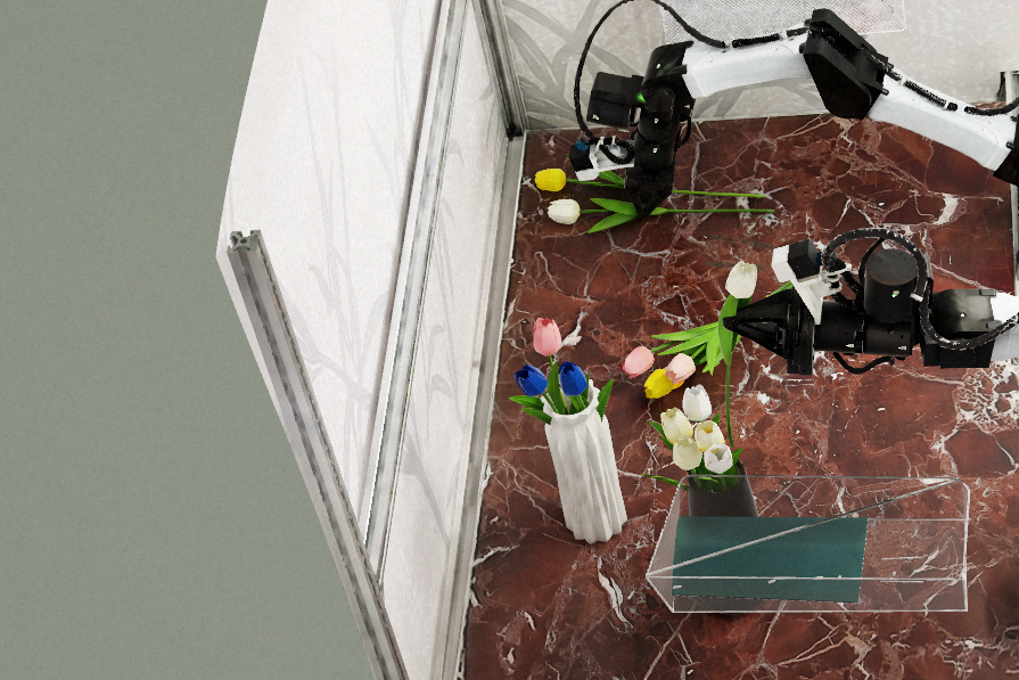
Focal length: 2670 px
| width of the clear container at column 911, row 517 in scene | 0.5 feet |
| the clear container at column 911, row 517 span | 1.1 feet |
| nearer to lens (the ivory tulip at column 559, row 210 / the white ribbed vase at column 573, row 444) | the white ribbed vase |
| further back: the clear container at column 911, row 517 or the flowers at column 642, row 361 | the flowers |
